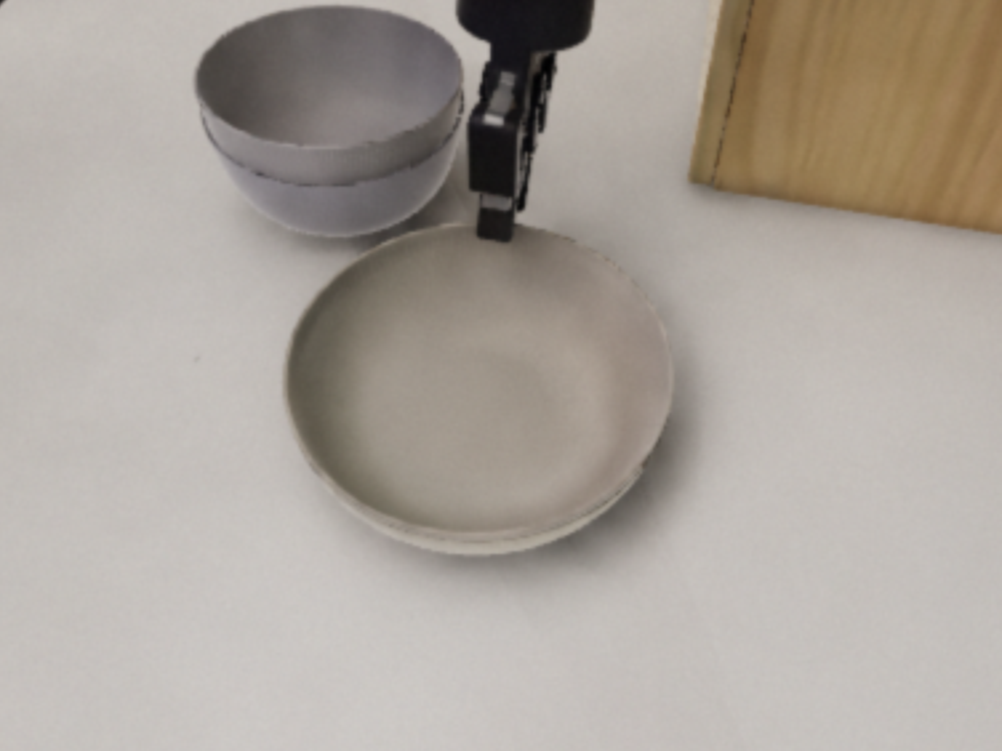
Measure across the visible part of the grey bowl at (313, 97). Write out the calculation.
True size ≈ 16.8 cm
Edge pixels: (195, 94), (461, 94)
Apparent size = 461 − 195 = 266 px
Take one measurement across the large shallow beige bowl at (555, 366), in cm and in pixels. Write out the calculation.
True size ≈ 22.0 cm
Edge pixels: (282, 380), (674, 380)
Apparent size = 674 − 282 = 392 px
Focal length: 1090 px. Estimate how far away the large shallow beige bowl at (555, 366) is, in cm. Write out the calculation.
Distance from the camera = focal length × true size / apparent size = 1090 × 22.0 / 392 = 61.2 cm
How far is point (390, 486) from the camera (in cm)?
60.8
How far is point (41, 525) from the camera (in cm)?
58.7
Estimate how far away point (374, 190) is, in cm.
67.6
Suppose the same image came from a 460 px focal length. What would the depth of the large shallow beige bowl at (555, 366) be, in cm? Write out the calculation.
Distance from the camera = focal length × true size / apparent size = 460 × 22.0 / 392 = 25.8 cm
